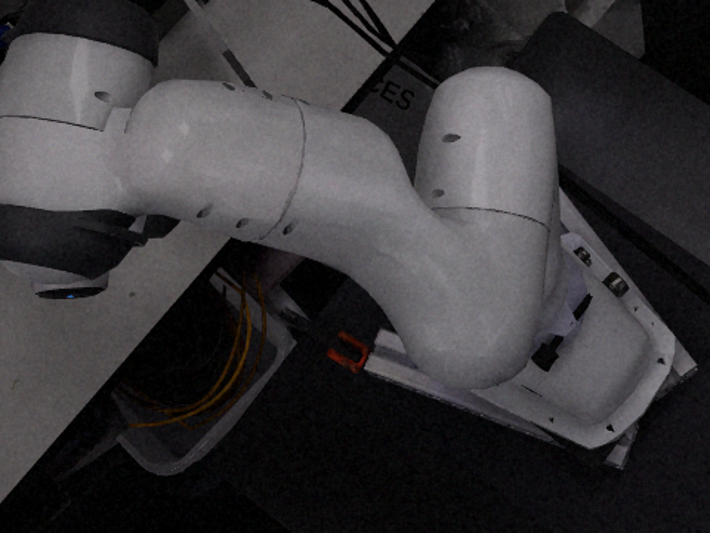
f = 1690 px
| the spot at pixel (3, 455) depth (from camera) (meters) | 2.02 |
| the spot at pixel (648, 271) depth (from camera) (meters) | 1.69 |
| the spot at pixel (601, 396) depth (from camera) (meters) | 1.55 |
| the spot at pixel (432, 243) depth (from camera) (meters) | 1.24 |
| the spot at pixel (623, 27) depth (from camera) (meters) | 2.71 |
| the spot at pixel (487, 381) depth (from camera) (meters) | 1.29 |
